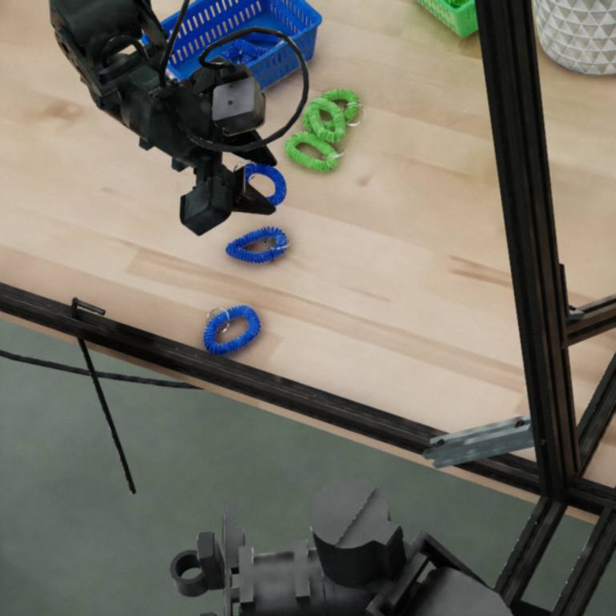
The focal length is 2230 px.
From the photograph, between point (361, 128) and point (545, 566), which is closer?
point (361, 128)

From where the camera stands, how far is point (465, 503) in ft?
9.60

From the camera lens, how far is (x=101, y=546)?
116.87 inches

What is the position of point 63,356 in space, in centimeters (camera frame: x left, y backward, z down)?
(34.8, -317.3, 6.8)

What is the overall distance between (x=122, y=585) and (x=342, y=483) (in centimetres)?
138.4

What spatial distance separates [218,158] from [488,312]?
0.28 metres

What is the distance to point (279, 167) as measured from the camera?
7.192 feet

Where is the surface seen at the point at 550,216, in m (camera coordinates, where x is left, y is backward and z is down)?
(-0.177, -1.633, -0.067)

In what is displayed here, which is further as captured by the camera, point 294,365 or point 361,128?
point 361,128

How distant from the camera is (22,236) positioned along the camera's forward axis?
2190 mm

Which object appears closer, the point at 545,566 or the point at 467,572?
the point at 467,572

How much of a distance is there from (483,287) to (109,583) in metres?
1.04

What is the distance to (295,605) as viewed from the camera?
163.5cm

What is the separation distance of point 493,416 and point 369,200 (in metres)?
0.28

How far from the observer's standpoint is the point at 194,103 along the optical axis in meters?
1.92

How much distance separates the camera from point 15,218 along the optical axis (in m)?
2.21

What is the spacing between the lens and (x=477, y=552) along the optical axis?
113.34 inches
